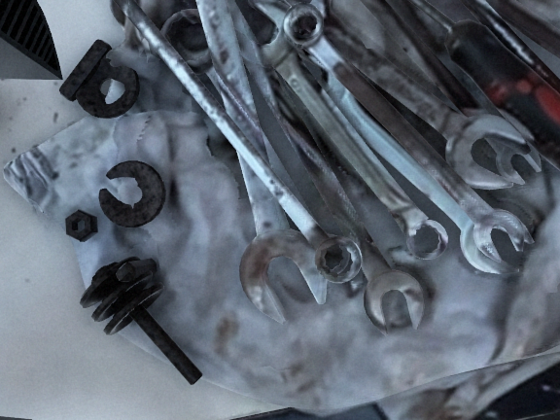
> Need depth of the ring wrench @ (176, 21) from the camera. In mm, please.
About 259 mm.
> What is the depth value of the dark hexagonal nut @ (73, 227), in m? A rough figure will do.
Somewhere near 0.26 m.
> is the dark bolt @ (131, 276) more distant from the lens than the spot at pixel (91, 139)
No
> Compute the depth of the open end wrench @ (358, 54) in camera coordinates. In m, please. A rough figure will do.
Somewhere near 0.26 m.
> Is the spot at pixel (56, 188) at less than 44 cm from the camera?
Yes
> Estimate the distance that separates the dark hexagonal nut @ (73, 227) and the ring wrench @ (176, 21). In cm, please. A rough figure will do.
Somewhere around 11 cm.
